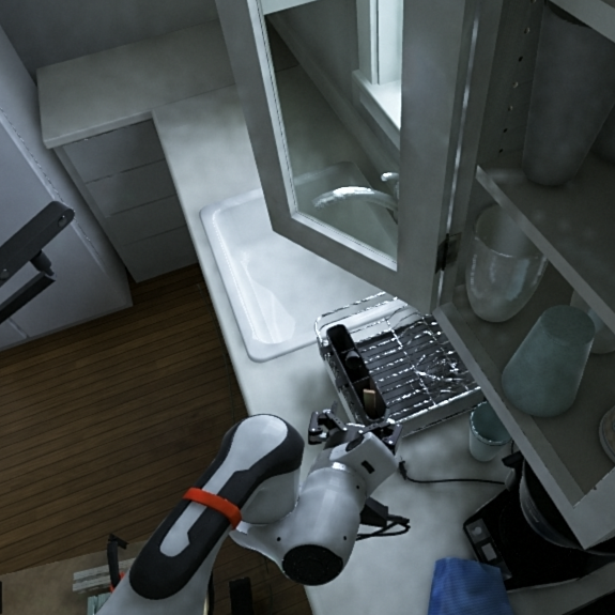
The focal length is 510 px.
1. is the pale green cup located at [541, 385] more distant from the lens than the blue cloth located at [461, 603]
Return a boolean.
False
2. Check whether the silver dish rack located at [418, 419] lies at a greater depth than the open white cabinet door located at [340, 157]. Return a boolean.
True
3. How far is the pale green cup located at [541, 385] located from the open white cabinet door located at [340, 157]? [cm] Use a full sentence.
The vector from the pale green cup located at [541, 385] to the open white cabinet door located at [340, 157] has a length of 35.9cm.
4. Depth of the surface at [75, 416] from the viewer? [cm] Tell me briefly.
The scene depth at the surface at [75, 416] is 233.2cm.
